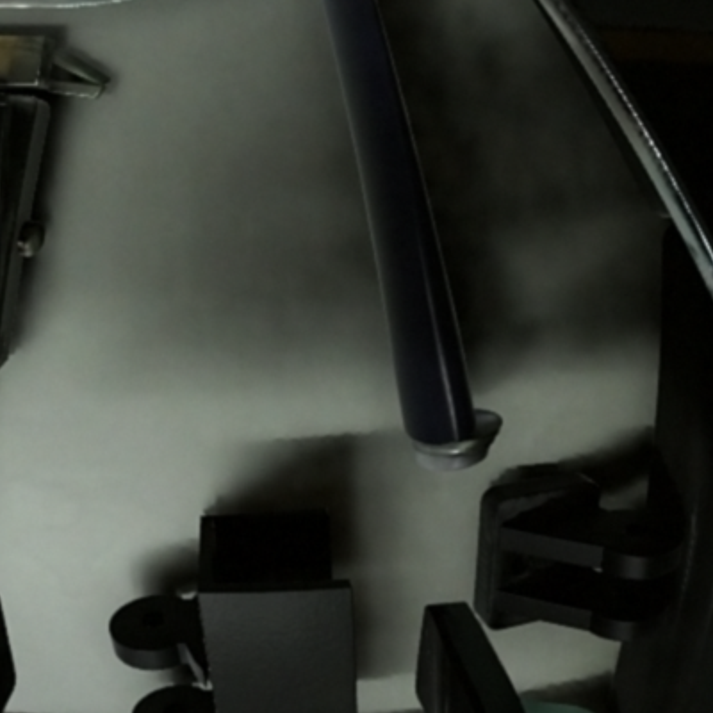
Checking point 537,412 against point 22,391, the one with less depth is point 22,391.
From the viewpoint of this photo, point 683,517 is 16 cm away.
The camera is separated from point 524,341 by 17 cm.
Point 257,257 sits 15 cm from the camera.
